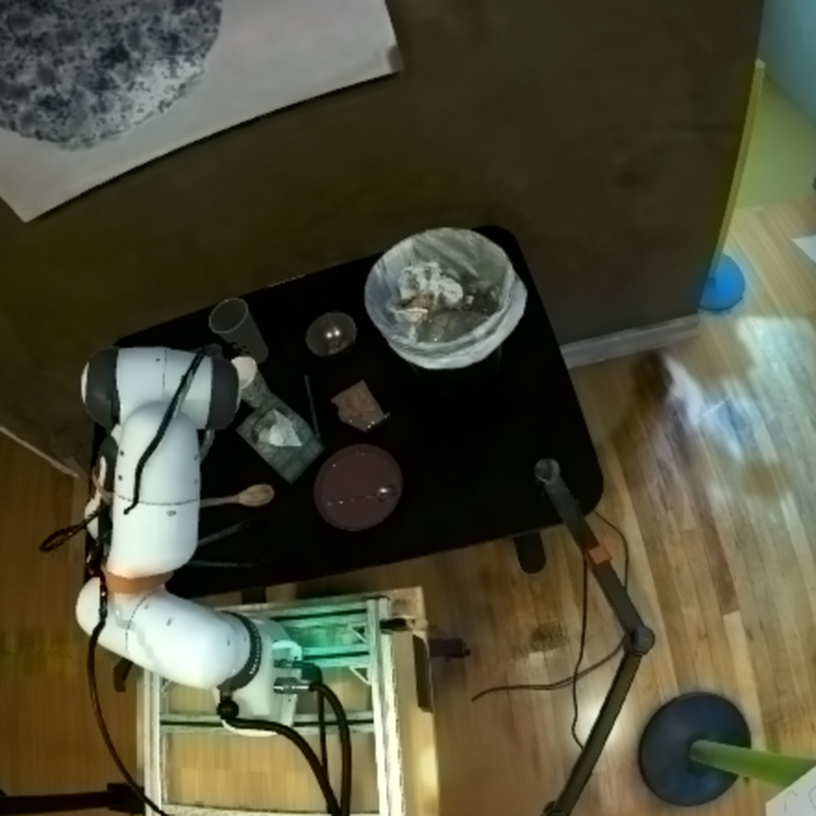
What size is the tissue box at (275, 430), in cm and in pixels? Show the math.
True size ≈ 16.2 cm
Opposite edges: (255, 410), (308, 464)
Size in pixels = sqrt((308 - 255)^2 + (464 - 410)^2) = 76 px
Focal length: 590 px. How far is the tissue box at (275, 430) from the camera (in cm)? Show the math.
Distance from the camera = focal length * true size / size in pixels = 590 * 16.2 / 76 = 125.8 cm
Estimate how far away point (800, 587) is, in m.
1.44
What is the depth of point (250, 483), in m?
1.30
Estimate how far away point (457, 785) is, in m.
1.52
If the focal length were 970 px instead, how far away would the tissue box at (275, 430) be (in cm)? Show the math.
Distance from the camera = focal length * true size / size in pixels = 970 * 16.2 / 76 = 206.8 cm
